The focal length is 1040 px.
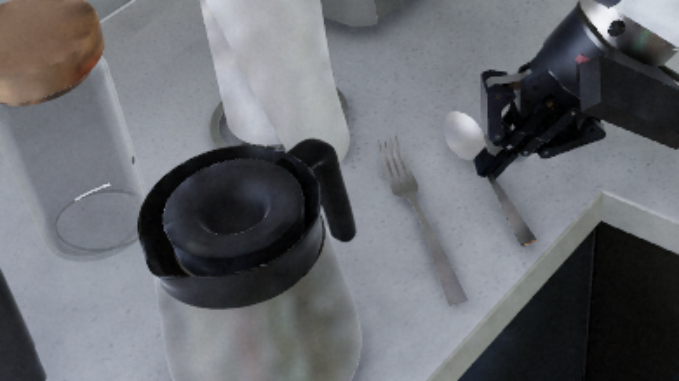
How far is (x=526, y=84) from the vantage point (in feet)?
2.761

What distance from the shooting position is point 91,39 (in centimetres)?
81.4

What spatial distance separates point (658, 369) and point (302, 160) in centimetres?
50.6

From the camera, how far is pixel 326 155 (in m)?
0.773

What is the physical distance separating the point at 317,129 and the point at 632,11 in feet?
1.200

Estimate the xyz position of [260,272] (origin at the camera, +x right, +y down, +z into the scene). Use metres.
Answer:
(-0.052, 0.053, 0.676)

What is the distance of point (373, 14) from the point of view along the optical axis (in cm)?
113.5

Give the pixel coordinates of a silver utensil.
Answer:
(446, 272)

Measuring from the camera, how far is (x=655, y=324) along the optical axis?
1021 millimetres

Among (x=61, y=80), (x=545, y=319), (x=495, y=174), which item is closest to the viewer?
(x=61, y=80)

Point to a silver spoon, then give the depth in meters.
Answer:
[458, 140], 0.970 meters

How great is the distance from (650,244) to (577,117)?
163mm

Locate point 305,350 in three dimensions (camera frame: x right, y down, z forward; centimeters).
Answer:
(-2.4, 11.4, 73.5)

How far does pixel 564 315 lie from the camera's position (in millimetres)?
1024

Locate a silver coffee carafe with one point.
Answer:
(248,374)

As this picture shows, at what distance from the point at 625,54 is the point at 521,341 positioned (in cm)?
30.0

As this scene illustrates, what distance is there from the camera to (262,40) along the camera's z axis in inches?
35.47

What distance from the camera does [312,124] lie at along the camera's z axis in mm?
959

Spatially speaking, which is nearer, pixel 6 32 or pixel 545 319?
pixel 6 32

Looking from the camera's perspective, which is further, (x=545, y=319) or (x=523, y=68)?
(x=545, y=319)
